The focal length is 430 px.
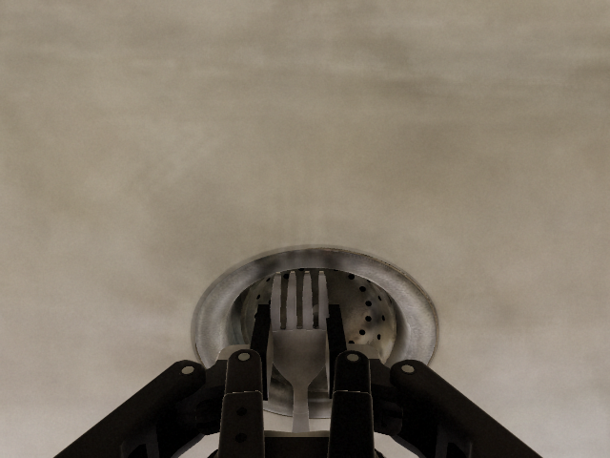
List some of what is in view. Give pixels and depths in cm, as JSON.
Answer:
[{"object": "silver fork", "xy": [300, 348], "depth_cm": 18.9}]

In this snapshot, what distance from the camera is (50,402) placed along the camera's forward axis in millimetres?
224

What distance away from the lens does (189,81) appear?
0.428ft

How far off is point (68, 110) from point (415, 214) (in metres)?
0.125

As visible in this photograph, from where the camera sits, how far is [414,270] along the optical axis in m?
0.178

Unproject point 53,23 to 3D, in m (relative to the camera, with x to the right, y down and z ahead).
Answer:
(-0.068, -0.056, 0.116)

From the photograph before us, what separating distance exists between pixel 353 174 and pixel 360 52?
0.043 metres

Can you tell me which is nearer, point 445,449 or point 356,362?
point 445,449

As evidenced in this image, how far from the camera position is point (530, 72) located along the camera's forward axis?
12.5 centimetres

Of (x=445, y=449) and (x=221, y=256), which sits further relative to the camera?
(x=221, y=256)

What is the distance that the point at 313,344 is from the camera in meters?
0.189

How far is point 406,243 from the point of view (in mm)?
169

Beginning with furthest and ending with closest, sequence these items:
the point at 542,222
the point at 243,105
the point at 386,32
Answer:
the point at 542,222 → the point at 243,105 → the point at 386,32

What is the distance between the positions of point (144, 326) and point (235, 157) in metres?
0.098

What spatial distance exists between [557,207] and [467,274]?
0.042 m

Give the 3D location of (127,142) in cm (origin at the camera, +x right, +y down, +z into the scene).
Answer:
(-6.0, -2.9, 14.4)

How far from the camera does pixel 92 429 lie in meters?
0.119

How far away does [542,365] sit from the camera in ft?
0.679
